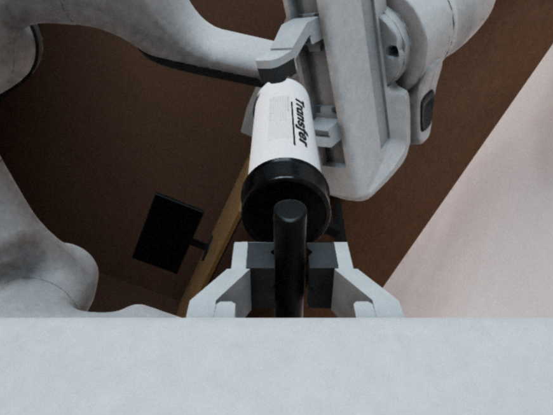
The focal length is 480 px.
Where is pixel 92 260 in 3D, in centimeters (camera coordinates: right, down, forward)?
(-26.8, 7.7, 69.6)

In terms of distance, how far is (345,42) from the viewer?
0.314 meters

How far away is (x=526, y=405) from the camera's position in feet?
0.339

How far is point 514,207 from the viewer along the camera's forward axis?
0.449 meters

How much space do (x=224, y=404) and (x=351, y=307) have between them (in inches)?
2.45

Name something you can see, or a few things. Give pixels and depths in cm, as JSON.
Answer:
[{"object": "white air pump", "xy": [286, 149], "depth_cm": 21.2}]

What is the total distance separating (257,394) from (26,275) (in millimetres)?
579

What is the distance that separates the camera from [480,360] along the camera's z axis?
113mm

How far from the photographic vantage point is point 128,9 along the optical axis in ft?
1.428

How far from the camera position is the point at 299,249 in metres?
0.154

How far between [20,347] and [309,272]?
0.085 metres

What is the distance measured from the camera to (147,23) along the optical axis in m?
0.449

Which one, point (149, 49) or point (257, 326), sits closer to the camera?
point (257, 326)

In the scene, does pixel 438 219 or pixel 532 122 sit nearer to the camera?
pixel 532 122

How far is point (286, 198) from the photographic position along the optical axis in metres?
0.195

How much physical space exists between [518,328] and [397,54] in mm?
268

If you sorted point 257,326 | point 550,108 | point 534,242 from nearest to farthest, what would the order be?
1. point 257,326
2. point 534,242
3. point 550,108

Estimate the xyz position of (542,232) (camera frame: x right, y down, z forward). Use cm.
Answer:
(22.3, 2.1, 40.4)
